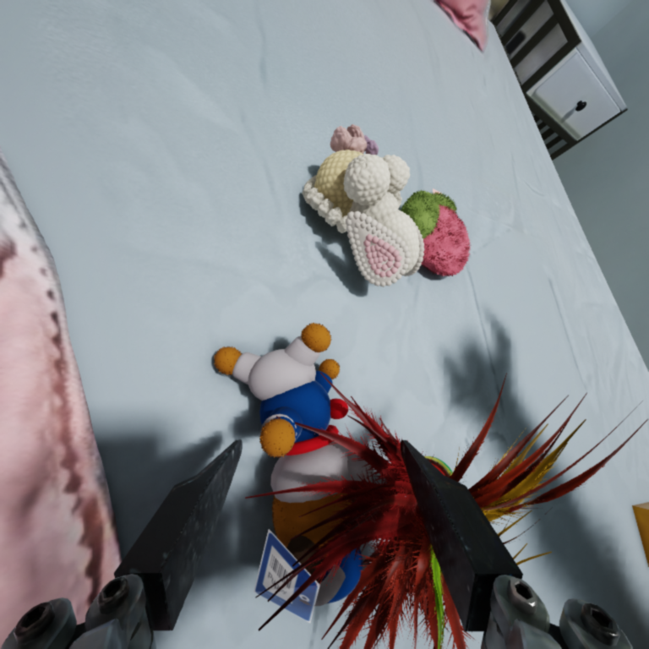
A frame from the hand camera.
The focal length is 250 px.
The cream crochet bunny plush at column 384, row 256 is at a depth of 18.9 cm.
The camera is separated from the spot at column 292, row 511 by 11.8 cm.
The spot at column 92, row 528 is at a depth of 11.3 cm.
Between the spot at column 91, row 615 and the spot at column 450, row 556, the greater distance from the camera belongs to the spot at column 450, row 556.
